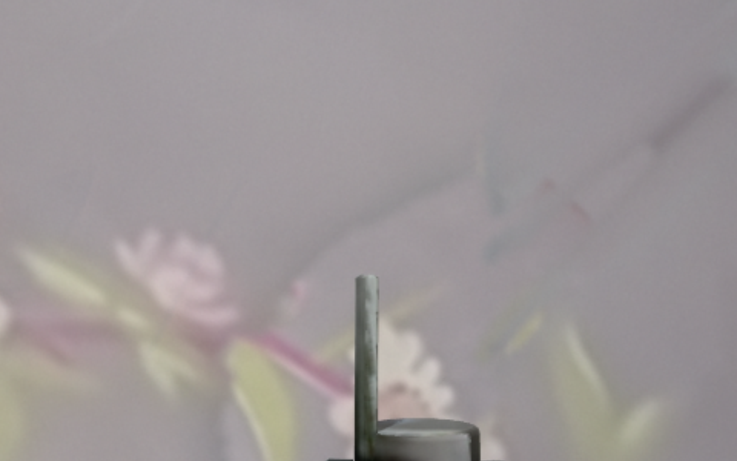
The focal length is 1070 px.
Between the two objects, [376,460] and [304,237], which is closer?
[376,460]

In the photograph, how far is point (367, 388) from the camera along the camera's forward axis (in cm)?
11.0

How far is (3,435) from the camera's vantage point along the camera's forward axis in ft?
0.596

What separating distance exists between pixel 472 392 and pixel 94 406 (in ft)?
0.207

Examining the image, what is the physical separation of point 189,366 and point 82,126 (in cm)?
4.4

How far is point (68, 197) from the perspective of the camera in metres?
0.181

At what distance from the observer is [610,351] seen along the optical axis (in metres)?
0.179

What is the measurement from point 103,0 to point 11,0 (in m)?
0.015

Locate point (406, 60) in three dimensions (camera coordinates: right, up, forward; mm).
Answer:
(6, 29, 179)

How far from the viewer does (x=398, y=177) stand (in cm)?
18.0

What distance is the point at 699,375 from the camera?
179 mm

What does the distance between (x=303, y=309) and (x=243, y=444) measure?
2.4 centimetres

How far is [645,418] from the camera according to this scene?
179mm

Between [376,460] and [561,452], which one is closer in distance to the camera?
[376,460]

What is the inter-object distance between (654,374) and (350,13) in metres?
0.079

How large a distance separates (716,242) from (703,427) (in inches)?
1.23

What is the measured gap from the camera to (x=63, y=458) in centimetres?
18.1

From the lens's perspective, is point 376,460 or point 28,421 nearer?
point 376,460

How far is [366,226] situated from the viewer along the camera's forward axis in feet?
0.590

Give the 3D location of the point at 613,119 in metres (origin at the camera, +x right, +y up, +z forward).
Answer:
(0.041, 0.019, 0.179)

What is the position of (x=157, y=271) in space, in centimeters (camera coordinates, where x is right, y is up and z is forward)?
(-3.5, -0.7, 18.1)
